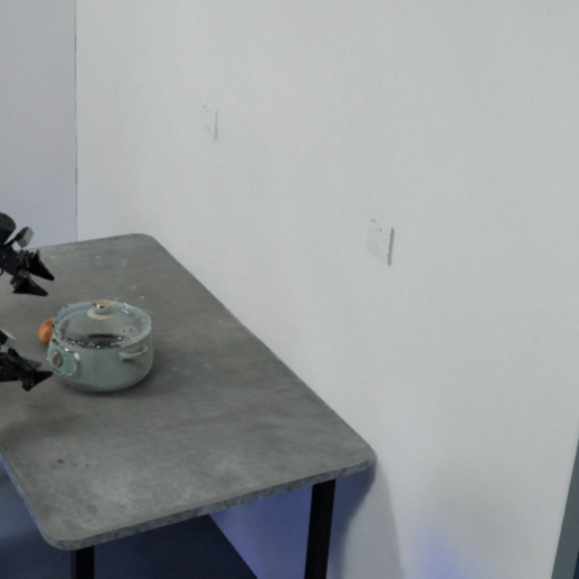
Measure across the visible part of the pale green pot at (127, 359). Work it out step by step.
Physical span ≈ 25.0 cm
Edges: (48, 360), (152, 359)
Span in pixels = √((152 − 48)² + (360 − 359)²) = 104 px
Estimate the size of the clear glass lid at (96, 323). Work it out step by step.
Physical span ≈ 23.5 cm
Edges: (52, 323), (150, 323)
Span in pixels = 150 − 52 = 98 px
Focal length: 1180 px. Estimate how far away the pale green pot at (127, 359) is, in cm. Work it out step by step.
Depth = focal length × physical span / span in pixels = 1180 × 25.0 / 104 = 283.7 cm
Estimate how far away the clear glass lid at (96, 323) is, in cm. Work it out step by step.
Depth = focal length × physical span / span in pixels = 1180 × 23.5 / 98 = 283.0 cm
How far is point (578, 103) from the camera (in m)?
1.97
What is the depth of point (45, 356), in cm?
298.9
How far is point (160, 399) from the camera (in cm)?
284.1
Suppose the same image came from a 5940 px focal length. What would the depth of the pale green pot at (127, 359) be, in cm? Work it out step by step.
Depth = focal length × physical span / span in pixels = 5940 × 25.0 / 104 = 1427.9 cm
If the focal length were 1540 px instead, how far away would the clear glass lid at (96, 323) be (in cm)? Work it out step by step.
Depth = focal length × physical span / span in pixels = 1540 × 23.5 / 98 = 369.3 cm
